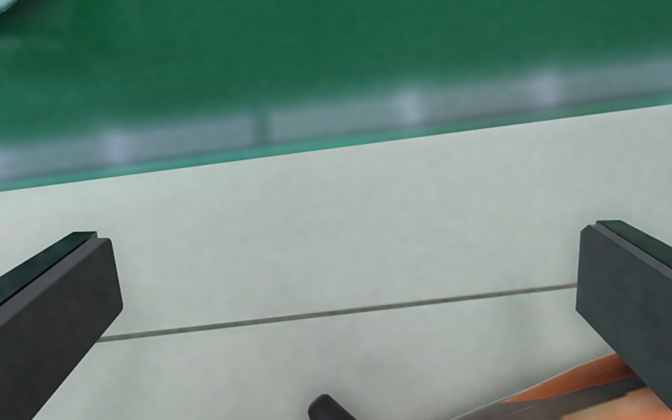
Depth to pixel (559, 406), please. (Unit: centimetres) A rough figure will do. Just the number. 8
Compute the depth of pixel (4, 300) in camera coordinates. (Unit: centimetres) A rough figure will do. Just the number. 5
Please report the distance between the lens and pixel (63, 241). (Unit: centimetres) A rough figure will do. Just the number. 7
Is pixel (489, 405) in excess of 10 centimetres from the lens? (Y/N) N
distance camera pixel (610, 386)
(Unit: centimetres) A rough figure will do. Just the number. 8
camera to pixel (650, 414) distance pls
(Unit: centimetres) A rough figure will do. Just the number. 8
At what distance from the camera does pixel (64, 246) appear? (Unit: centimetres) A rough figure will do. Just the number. 7
